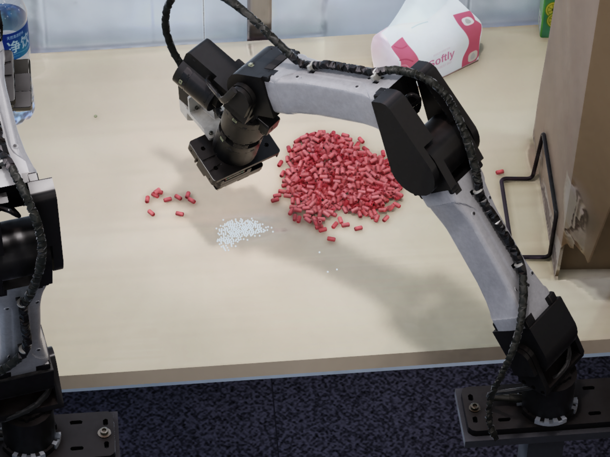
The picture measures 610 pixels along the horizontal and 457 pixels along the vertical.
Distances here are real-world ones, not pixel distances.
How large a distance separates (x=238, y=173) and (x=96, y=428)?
378mm

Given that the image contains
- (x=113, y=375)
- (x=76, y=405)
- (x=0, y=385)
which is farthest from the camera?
(x=76, y=405)

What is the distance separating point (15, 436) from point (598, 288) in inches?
30.46

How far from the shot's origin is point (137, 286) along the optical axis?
282.2cm

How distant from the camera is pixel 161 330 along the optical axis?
109.05 inches

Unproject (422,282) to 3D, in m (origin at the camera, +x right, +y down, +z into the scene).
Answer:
(0.151, 0.069, 2.835)

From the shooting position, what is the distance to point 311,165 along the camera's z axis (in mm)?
2968

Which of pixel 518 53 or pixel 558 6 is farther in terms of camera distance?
pixel 518 53

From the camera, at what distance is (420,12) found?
3.09 metres

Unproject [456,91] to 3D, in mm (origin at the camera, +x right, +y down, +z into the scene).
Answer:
(212, -192, 3098)

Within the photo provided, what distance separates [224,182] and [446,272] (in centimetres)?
31.3

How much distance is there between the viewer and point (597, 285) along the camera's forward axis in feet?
9.30

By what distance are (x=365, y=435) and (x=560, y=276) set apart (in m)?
0.85

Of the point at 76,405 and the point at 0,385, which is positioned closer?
the point at 0,385

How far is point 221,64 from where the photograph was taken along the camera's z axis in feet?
8.85

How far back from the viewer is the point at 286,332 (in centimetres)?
277.0

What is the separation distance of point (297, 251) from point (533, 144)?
38.4 centimetres

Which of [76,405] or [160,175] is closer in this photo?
[160,175]

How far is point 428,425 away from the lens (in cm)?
363.0

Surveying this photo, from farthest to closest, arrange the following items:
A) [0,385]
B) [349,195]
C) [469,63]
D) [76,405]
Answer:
[76,405] > [469,63] > [349,195] > [0,385]

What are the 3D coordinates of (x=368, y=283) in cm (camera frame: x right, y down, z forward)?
(8.1, 7.0, 283.2)

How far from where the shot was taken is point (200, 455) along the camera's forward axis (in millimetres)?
3578

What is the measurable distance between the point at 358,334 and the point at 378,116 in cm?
38.1
